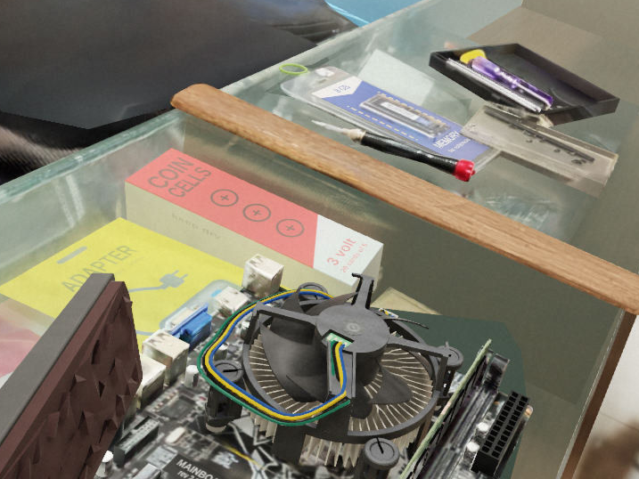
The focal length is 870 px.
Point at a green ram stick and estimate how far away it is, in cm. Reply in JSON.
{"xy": [470, 379], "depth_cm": 41.6}
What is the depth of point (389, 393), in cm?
36.5
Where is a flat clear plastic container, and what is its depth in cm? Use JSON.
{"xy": [514, 146], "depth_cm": 71.6}
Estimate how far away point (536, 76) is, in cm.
90.0
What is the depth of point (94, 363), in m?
0.125
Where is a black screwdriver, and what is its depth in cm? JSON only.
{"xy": [431, 159], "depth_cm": 65.5}
